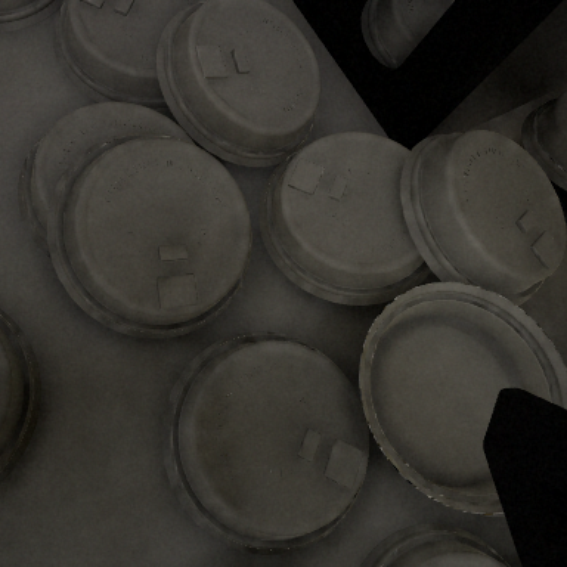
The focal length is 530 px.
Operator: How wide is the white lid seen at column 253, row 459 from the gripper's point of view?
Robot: 7.7 cm.
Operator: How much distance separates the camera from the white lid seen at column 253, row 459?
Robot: 18.8 cm.
